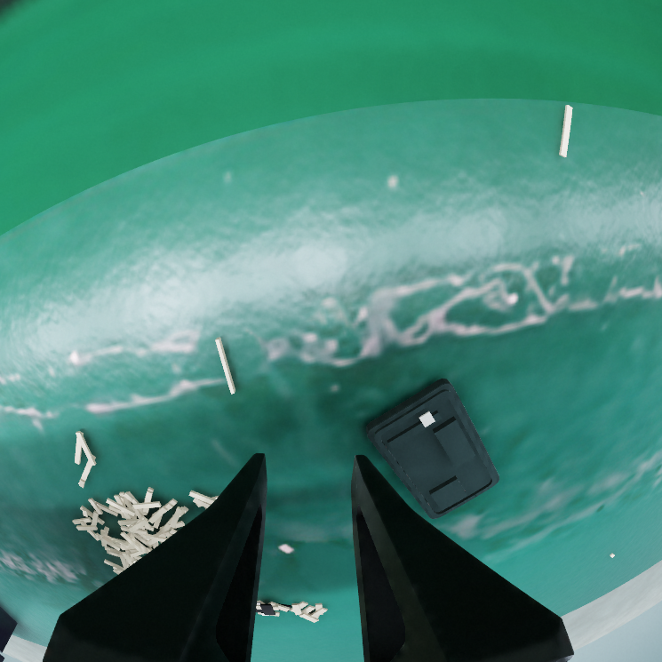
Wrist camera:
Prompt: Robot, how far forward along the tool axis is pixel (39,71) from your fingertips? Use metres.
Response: About 0.068 m.

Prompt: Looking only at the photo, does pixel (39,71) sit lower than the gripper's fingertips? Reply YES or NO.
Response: NO.

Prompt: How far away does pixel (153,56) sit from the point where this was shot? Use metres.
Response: About 0.106 m.

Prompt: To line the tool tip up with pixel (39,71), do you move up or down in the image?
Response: Up.

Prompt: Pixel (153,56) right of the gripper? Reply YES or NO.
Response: NO.

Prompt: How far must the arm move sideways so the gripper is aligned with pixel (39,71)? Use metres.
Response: 0.122 m left.

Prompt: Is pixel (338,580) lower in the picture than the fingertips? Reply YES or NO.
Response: YES.

